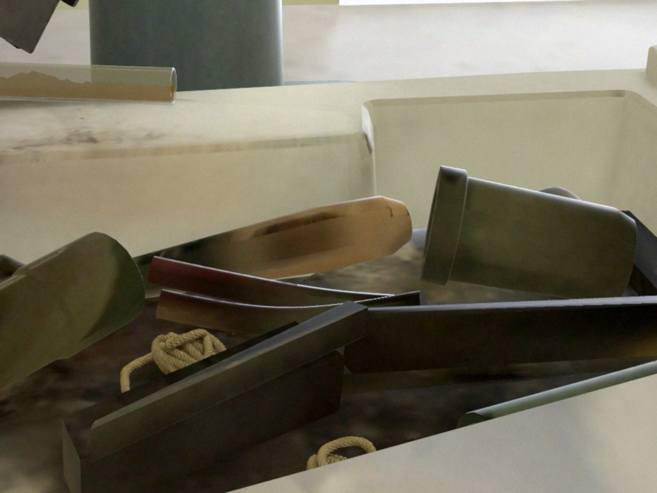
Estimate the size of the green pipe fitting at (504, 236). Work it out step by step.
Actual span ≈ 9.6 cm
Opposite edges: (427, 222), (633, 260)
Span in pixels = √((633 − 427)² + (260 − 222)²) = 209 px
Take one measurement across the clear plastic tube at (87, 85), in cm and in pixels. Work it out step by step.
Actual span ≈ 1.9 cm
Opposite edges: (87, 102), (88, 64)
Span in pixels = √((88 − 87)² + (102 − 64)²) = 38 px
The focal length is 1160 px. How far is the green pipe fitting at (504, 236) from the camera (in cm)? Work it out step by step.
Depth = focal length × actual span / span in pixels = 1160 × 9.6 / 209 = 53.3 cm
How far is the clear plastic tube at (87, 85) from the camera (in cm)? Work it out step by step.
Depth = focal length × actual span / span in pixels = 1160 × 1.9 / 38 = 58.0 cm
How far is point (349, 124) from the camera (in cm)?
57.6
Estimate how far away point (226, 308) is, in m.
0.503
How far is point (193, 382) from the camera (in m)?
0.395
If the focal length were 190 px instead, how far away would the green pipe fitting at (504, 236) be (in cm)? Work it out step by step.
Depth = focal length × actual span / span in pixels = 190 × 9.6 / 209 = 8.7 cm
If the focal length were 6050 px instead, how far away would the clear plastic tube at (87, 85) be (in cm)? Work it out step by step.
Depth = focal length × actual span / span in pixels = 6050 × 1.9 / 38 = 302.5 cm
